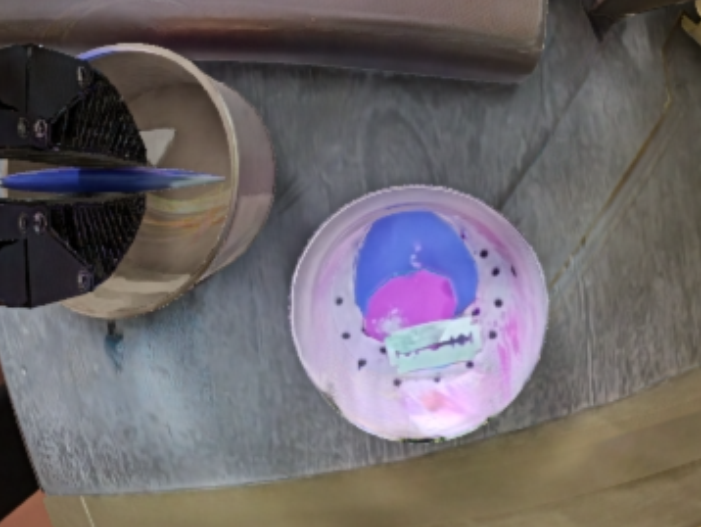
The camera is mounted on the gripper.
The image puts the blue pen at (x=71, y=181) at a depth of 17.9 centimeters.
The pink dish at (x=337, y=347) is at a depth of 25.8 centimeters.
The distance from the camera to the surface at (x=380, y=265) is 25.7 centimeters.
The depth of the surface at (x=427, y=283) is 25.5 centimeters.
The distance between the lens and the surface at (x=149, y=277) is 25.2 centimeters.
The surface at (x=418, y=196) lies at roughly 23.4 centimeters from the camera.
